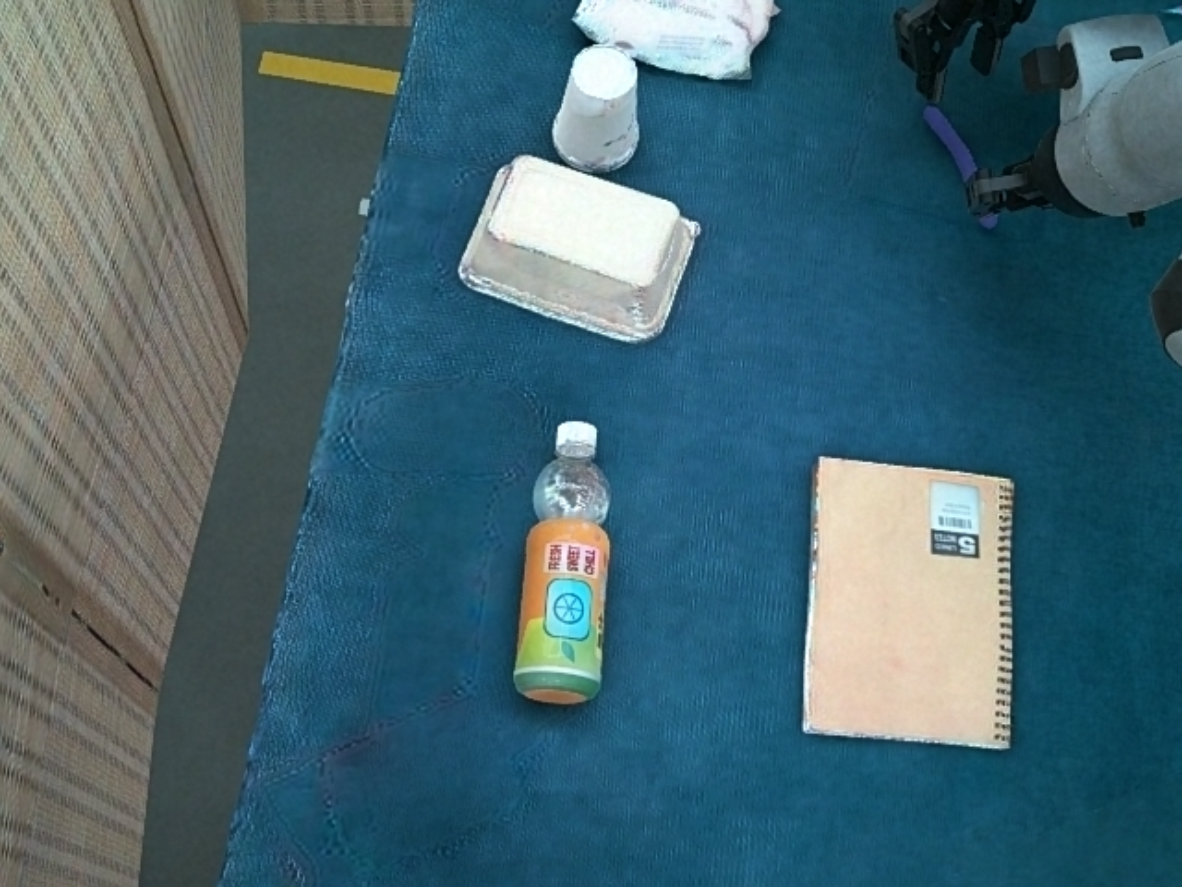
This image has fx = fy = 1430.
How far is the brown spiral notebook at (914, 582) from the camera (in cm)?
109.0
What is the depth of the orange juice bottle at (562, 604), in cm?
106.0
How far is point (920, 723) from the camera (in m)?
1.037
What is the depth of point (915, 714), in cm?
103.9
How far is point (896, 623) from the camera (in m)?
1.060
